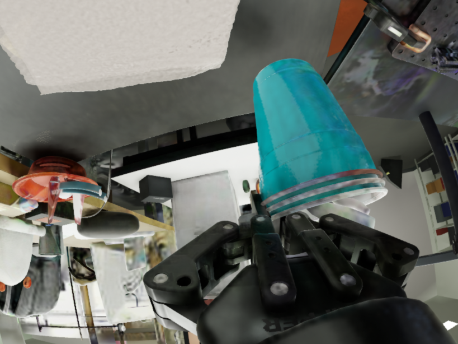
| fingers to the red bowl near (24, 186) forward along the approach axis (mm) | 158 |
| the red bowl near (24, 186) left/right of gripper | left |
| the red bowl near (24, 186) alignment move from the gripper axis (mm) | left by 389, down by 31 |
